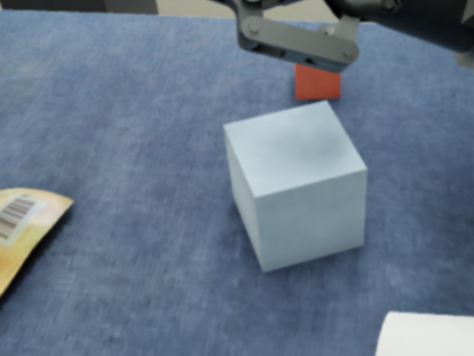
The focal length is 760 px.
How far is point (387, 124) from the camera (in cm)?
58.0
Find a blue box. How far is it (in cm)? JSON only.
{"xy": [305, 180], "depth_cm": 44.0}
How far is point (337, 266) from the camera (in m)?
0.480
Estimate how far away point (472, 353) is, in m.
0.363
